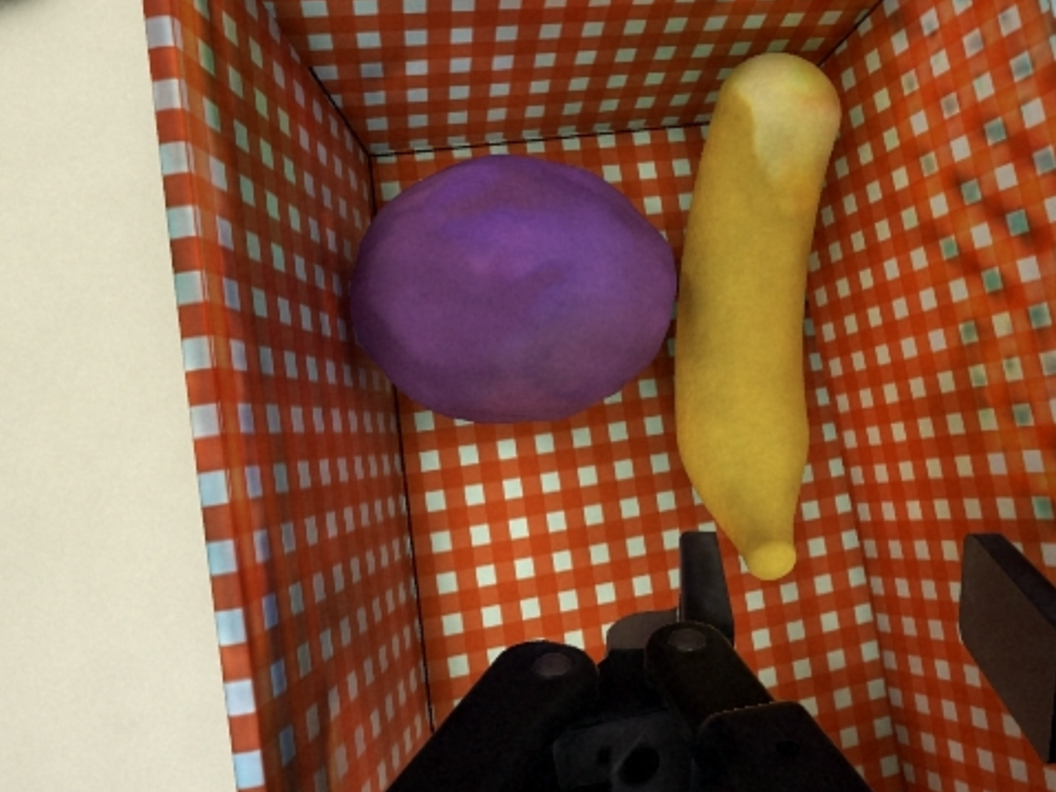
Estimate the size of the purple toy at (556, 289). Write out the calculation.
Actual span ~ 7.5 cm
Edges: (351, 289), (676, 289)
Span in pixels = 676 - 351 = 325 px
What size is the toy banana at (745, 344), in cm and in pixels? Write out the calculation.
Actual span ~ 12.0 cm
Edges: (727, 533), (774, 53)
Span in pixels = sqrt((774 - 727)**2 + (533 - 53)**2) = 482 px
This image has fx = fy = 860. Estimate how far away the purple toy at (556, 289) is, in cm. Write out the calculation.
Depth = focal length * actual span / span in pixels = 860 * 7.5 / 325 = 19.8 cm
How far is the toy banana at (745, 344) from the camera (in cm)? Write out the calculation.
Depth = focal length * actual span / span in pixels = 860 * 12.0 / 482 = 21.4 cm
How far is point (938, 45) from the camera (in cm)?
20.8
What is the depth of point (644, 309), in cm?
20.0
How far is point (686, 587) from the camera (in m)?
0.140
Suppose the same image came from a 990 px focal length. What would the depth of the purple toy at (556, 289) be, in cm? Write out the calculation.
Depth = focal length * actual span / span in pixels = 990 * 7.5 / 325 = 22.8 cm
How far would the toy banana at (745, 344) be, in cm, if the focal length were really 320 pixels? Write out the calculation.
Depth = focal length * actual span / span in pixels = 320 * 12.0 / 482 = 8.0 cm
